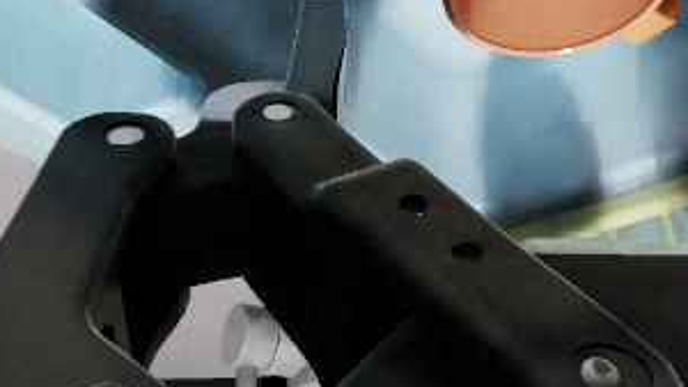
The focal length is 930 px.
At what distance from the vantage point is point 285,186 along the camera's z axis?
108 mm

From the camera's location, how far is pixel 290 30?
0.798ft

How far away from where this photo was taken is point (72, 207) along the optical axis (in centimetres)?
10.1

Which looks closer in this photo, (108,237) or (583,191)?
(108,237)

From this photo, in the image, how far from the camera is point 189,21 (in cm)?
21.0

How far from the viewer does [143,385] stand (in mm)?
81

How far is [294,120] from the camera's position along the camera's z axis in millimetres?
117

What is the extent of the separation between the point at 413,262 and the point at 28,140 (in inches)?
7.35

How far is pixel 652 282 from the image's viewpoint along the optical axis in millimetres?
96

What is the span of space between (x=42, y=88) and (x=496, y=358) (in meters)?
0.19

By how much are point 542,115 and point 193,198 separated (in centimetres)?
20.3

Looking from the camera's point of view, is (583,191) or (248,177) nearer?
(248,177)

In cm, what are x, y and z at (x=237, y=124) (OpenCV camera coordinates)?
(-1.3, -0.9, 11.7)

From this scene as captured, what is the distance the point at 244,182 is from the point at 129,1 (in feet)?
0.33

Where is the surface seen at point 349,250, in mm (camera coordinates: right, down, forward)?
(1, 6, 98)

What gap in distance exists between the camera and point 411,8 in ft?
0.97

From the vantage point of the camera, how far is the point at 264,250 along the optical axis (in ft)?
0.41

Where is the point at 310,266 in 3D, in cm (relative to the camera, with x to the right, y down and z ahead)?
(-0.4, 1.0, 12.8)
